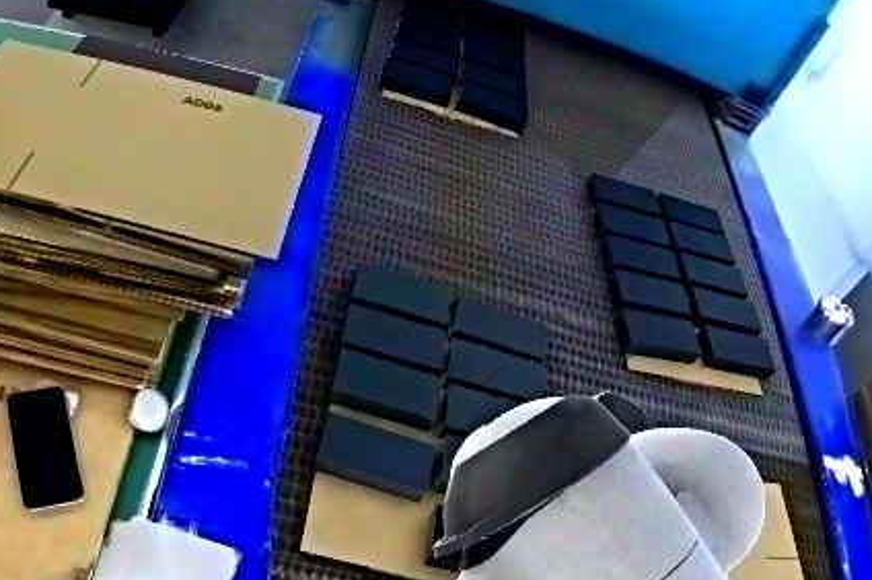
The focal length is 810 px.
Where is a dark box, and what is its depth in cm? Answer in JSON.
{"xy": [387, 395], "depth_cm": 113.7}
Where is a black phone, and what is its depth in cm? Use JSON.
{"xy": [42, 472], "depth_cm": 90.8}
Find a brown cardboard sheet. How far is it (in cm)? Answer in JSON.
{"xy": [219, 198], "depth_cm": 94.5}
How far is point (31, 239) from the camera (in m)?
0.851
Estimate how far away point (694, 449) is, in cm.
45.8
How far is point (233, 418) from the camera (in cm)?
106.9
